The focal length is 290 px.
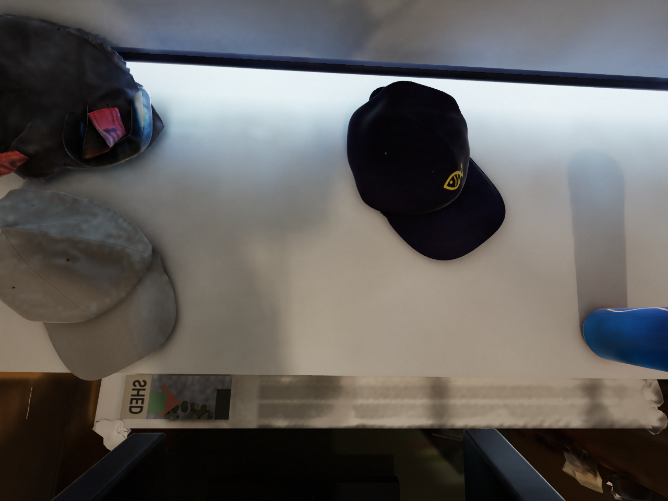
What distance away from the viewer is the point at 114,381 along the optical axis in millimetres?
502

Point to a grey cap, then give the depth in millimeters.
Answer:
(106, 270), 331 millimeters

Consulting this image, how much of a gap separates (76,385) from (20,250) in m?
0.29

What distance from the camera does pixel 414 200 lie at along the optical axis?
0.38m

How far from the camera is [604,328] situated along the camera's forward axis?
1.201ft

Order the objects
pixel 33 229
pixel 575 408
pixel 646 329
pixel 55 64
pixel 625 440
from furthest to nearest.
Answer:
pixel 625 440
pixel 575 408
pixel 55 64
pixel 646 329
pixel 33 229

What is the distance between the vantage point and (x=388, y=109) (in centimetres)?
36.9

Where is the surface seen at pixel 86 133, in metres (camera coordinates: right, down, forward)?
(-0.324, -0.153, 0.378)

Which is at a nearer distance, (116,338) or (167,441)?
(116,338)

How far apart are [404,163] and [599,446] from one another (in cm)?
95.6

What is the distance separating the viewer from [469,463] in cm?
5.9

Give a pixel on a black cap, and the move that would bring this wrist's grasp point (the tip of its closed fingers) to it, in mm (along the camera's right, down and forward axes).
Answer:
(462, 203), offset (184, -115, 339)

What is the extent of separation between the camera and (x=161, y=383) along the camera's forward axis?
50.4 cm

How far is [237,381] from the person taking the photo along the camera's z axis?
1.676 feet

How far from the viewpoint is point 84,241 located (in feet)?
1.02

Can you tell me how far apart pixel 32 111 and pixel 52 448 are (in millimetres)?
484

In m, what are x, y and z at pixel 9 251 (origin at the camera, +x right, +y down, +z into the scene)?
(-0.327, 0.001, 0.291)

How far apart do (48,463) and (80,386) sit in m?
0.11

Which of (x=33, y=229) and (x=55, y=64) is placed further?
(x=55, y=64)
